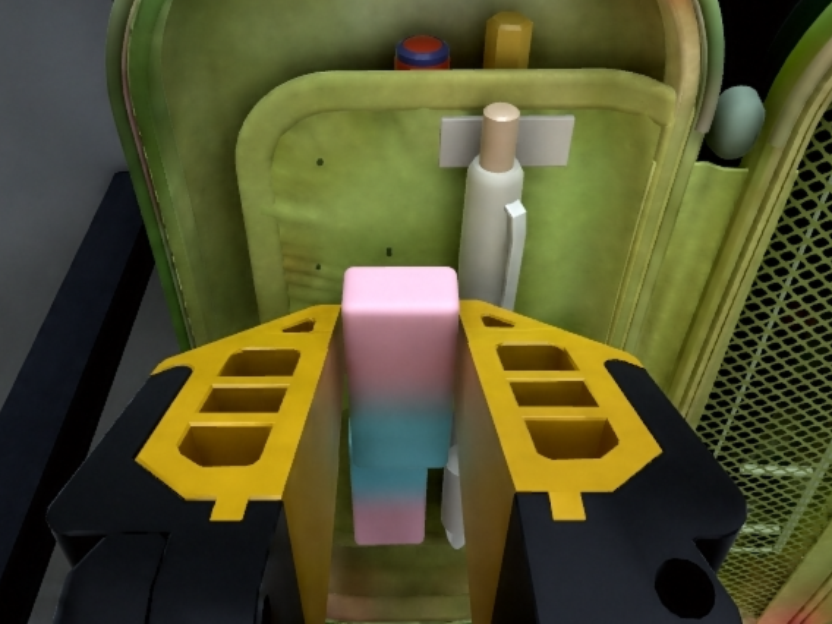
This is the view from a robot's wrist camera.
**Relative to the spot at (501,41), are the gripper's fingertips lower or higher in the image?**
lower

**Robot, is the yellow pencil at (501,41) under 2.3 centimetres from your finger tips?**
no

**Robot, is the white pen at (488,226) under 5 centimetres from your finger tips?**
yes

